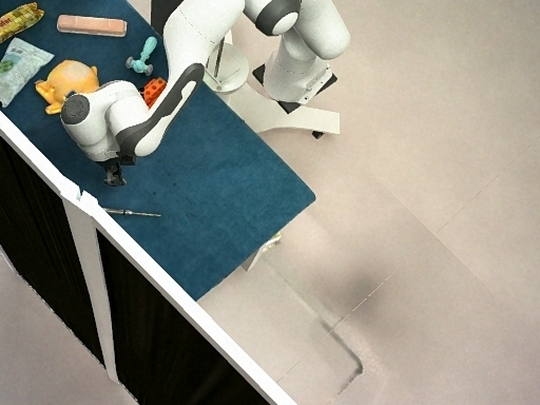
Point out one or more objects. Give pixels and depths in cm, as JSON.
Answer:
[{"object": "light blue toy hammer", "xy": [139, 69], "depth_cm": 196.1}, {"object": "white snack bag", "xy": [15, 57], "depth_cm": 190.1}, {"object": "pink long box", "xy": [93, 27], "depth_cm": 198.7}, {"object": "yellow snack bag", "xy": [12, 25], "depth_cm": 193.4}]

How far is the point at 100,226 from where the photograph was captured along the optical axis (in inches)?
28.35

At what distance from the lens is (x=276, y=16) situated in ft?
4.565

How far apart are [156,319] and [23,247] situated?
0.759 meters

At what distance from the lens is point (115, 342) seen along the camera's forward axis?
4.875 ft

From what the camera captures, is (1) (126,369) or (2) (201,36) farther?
(1) (126,369)

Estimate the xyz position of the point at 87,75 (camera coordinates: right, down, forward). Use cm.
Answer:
(-50.4, -35.0, 186.2)

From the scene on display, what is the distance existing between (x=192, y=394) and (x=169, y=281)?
504 mm

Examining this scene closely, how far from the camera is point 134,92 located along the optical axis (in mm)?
1488

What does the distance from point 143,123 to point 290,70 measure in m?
0.602

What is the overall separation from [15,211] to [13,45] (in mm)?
919

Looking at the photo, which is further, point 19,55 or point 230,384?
point 19,55

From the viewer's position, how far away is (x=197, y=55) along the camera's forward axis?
1398 millimetres

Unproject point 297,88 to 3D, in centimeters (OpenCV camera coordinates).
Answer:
(8.1, -33.3, 196.7)

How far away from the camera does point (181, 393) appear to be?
1.252 meters

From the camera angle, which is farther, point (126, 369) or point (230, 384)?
point (126, 369)

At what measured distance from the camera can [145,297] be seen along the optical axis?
85.2 centimetres

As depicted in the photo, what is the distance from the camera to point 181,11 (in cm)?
137.8
